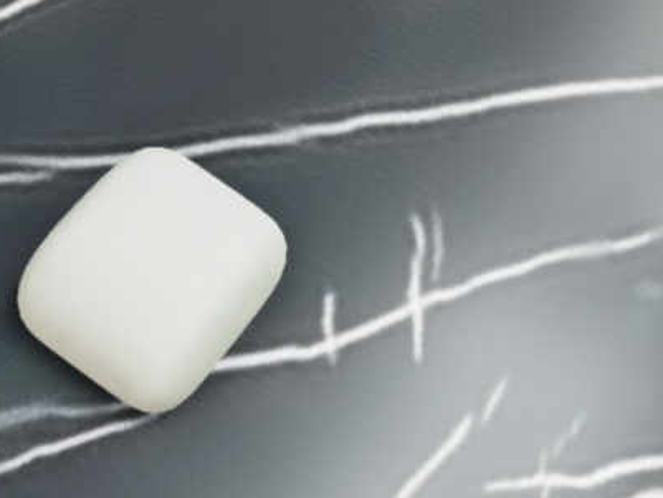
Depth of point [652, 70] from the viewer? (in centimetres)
40.5 cm
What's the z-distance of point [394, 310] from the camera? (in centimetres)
33.5 cm
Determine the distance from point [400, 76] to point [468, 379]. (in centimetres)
12.4 cm
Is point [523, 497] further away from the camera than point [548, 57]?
no
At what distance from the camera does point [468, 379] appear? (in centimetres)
32.9 cm
